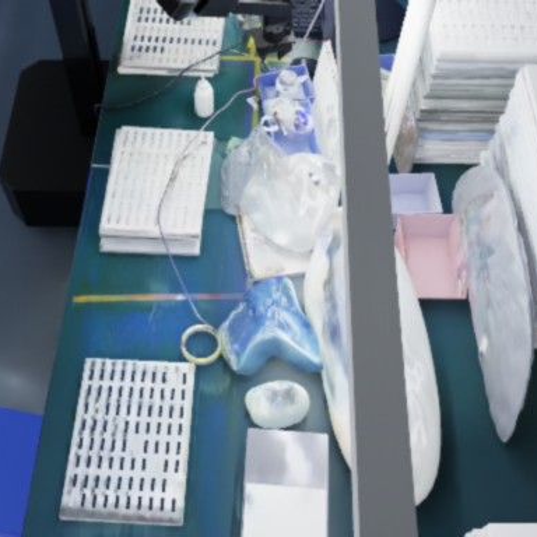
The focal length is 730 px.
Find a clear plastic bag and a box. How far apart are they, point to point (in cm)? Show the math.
Clear plastic bag: at (281, 185), depth ≈ 163.8 cm
Box: at (284, 502), depth ≈ 127.4 cm
Gap across the image ≈ 59.7 cm
Depth gap = 163.8 − 127.4 = 36.4 cm
Straight-line distance = √(gap across the image² + depth gap²) = √(59.7² + 36.4²) = 69.9 cm
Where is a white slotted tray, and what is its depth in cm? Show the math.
Pixel: (112, 483)
Edges: (121, 522), (133, 361)
Apparent span = √((133 − 121)² + (522 − 361)²) = 161 px
True span ≈ 31.8 cm
Distance = focal length × true span ÷ apparent span = 730 × 31.8 ÷ 161 = 144.2 cm
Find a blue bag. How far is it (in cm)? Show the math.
Pixel: (258, 332)
Edges: (219, 327), (310, 323)
Apparent span = √((310 − 219)² + (327 − 323)²) = 91 px
True span ≈ 18.9 cm
Distance = focal length × true span ÷ apparent span = 730 × 18.9 ÷ 91 = 151.6 cm
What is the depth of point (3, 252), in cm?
253.6
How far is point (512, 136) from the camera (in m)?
1.49
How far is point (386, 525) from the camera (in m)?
0.71
